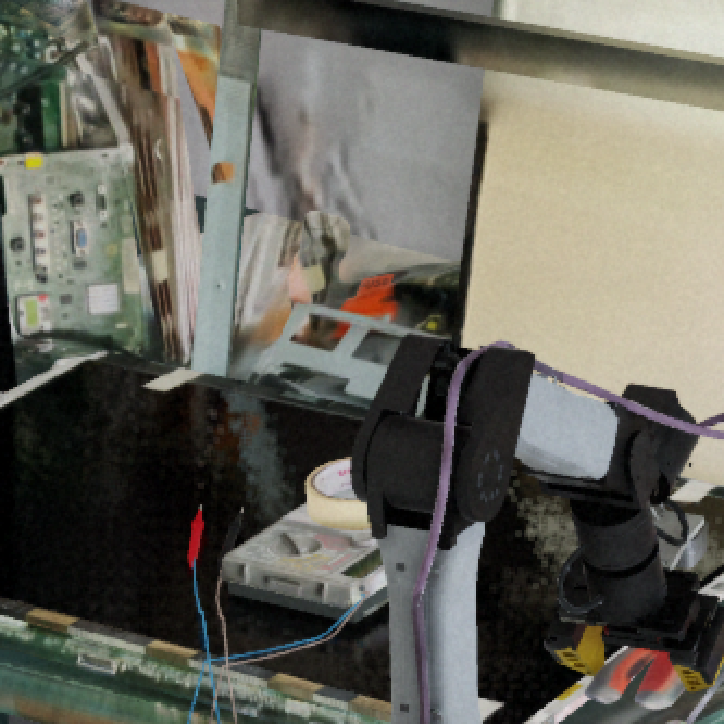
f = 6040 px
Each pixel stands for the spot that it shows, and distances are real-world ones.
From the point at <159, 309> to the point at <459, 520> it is 1.5 meters.
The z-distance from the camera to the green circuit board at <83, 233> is 5.5 meters.
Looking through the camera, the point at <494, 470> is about 4.1 meters away.
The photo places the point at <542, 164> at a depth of 5.2 meters.
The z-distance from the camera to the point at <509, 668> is 4.6 meters.
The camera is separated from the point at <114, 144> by 5.5 meters.
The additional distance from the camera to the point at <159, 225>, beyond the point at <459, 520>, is 1.4 meters.
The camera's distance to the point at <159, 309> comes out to 5.5 meters.
